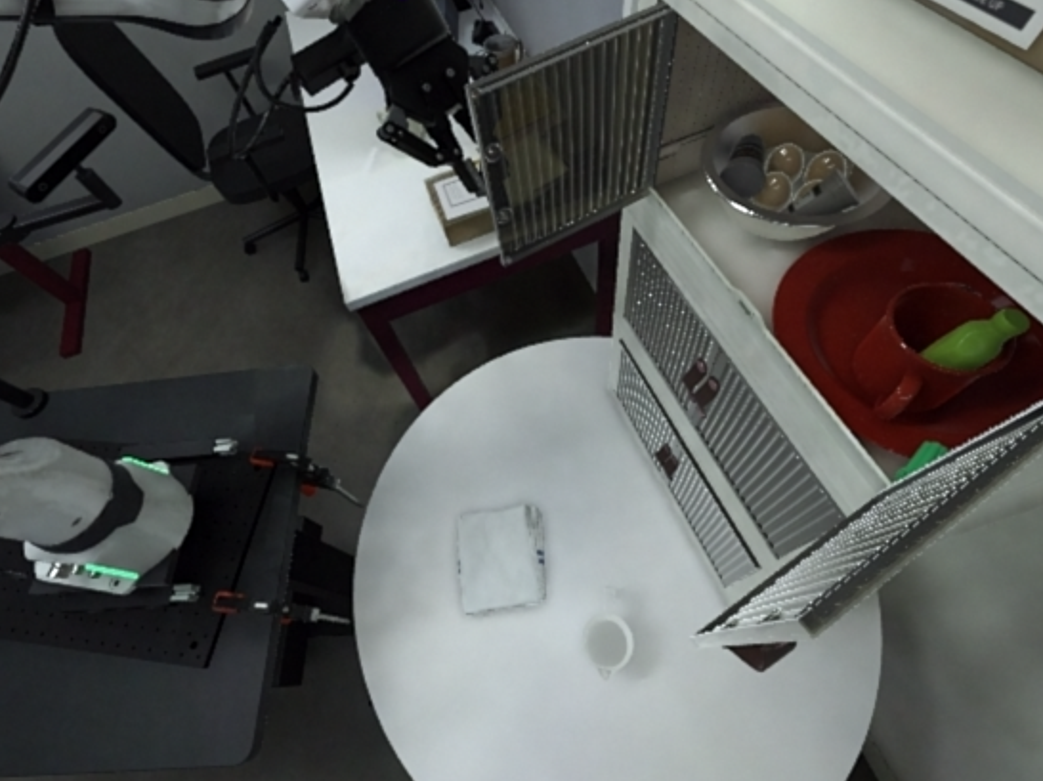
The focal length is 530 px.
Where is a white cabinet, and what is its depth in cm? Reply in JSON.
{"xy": [936, 94], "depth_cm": 28.3}
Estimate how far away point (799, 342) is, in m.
0.50
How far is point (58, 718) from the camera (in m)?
0.72
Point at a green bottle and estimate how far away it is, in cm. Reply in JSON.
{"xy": [1005, 323], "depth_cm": 37.4}
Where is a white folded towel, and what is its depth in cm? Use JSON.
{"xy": [516, 579], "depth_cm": 93.0}
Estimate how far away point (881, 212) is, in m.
0.59
